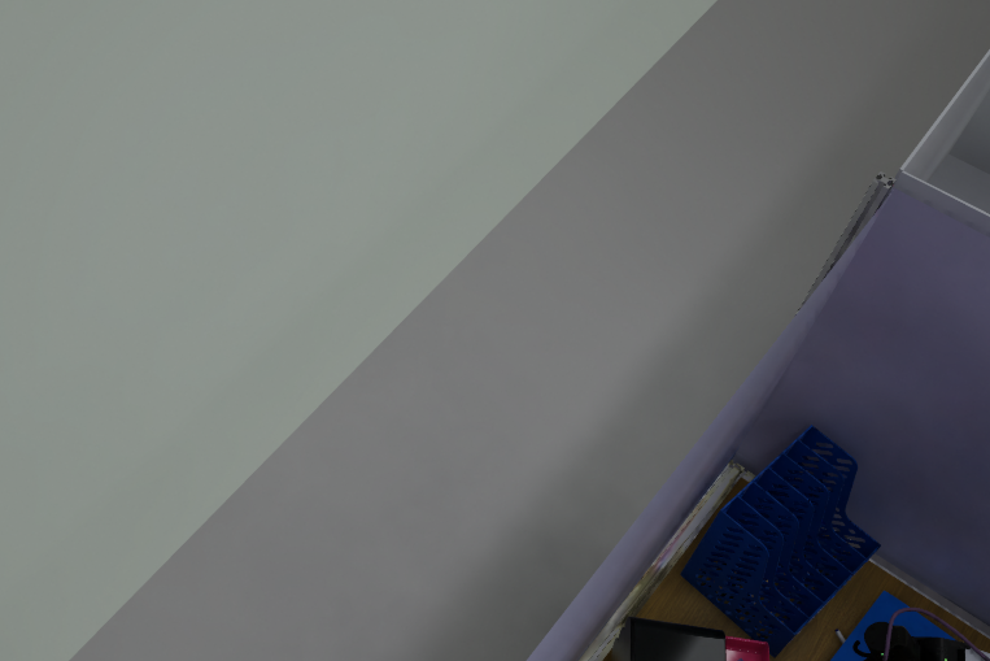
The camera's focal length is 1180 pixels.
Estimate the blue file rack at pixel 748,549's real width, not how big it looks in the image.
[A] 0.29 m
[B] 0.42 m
B
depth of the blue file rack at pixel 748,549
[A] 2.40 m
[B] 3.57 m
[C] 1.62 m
A
